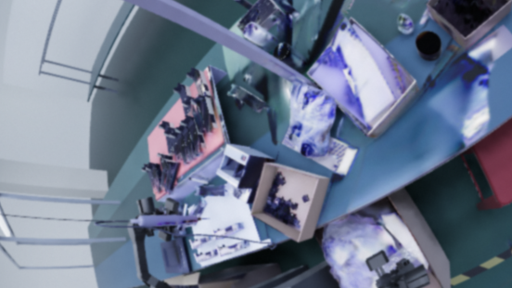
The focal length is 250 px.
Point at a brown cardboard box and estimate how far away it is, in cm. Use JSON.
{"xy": [302, 231], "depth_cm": 70.1}
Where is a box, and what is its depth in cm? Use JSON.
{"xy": [484, 6], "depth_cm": 43.3}
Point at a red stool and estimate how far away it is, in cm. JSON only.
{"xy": [507, 163], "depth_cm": 55.7}
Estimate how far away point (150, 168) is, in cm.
119.0
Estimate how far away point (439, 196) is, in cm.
104.1
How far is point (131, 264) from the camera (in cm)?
168.1
